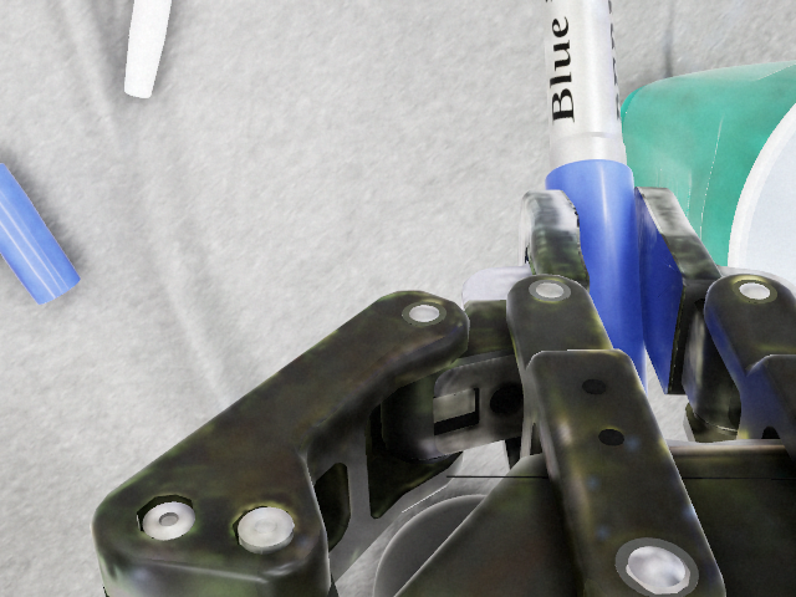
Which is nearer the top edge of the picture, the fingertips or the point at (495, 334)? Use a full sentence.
The fingertips are closer to the top edge than the point at (495, 334).
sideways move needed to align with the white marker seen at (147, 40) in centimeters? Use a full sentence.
Seen from the wrist camera, the white marker seen at (147, 40) is offset from the fingertips by 11.6 cm to the left.
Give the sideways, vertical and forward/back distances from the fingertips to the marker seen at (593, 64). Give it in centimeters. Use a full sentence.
The three-part move needed to put the fingertips on the marker seen at (593, 64) is 0.0 cm to the right, 3.0 cm up and 1.6 cm forward.
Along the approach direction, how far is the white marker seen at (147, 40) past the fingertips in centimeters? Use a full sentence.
Counting only the direction the gripper points, the white marker seen at (147, 40) is ahead of the jaw tips by 11.8 cm.
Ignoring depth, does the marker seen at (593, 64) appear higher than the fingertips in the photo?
Yes.
